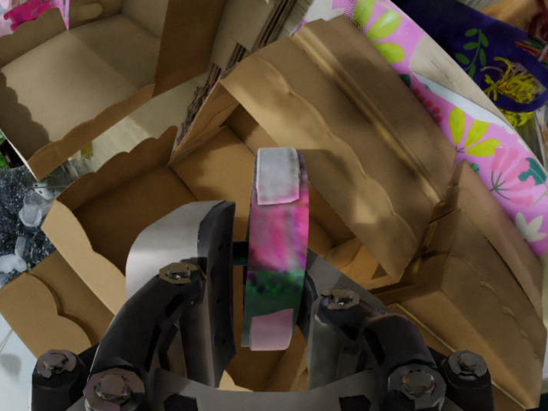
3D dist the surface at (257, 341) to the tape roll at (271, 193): 1.9 inches
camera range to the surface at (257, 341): 4.3 inches
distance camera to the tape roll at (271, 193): 4.1 inches
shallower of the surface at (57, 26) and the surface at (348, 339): the surface at (348, 339)
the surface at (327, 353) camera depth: 3.0 inches
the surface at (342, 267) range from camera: 9.7 inches
